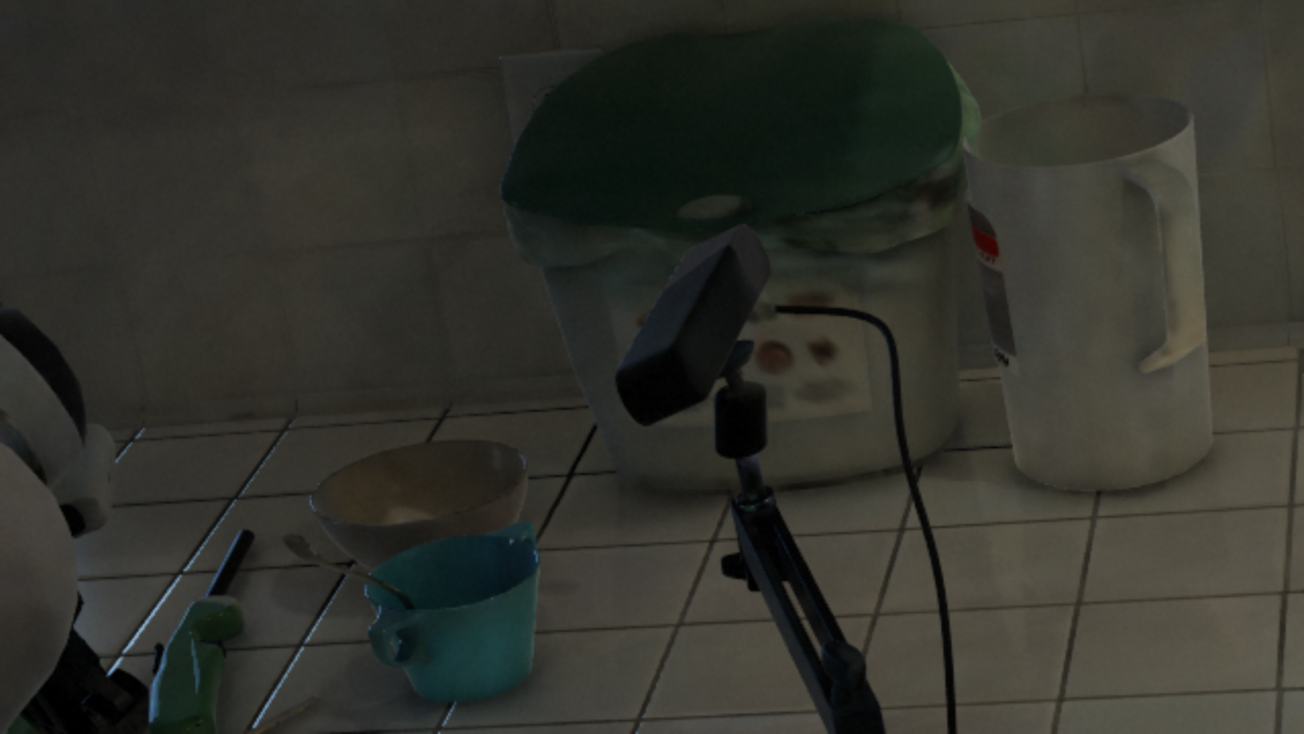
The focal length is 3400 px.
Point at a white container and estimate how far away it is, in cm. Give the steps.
Position in the image: (1084, 302)
Endpoints: (1074, 96), (1110, 488)
Apparent size = √((1110 − 1074)² + (488 − 96)²) = 394 px
Actual size ≈ 23.8 cm
Distance = focal length × actual size ÷ apparent size = 3400 × 23.8 ÷ 394 = 205.4 cm
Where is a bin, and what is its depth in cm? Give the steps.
Position in the image: (685, 109)
Endpoints: (511, 152), (961, 103)
Apparent size = √((961 − 511)² + (152 − 103)²) = 453 px
Actual size ≈ 27.6 cm
Distance = focal length × actual size ÷ apparent size = 3400 × 27.6 ÷ 453 = 207.2 cm
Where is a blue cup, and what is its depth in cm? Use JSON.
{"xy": [487, 602], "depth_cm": 182.3}
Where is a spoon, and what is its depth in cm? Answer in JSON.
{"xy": [296, 545], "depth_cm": 174.6}
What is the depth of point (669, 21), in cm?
216.2
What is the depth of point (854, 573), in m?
1.937
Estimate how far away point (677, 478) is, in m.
2.072
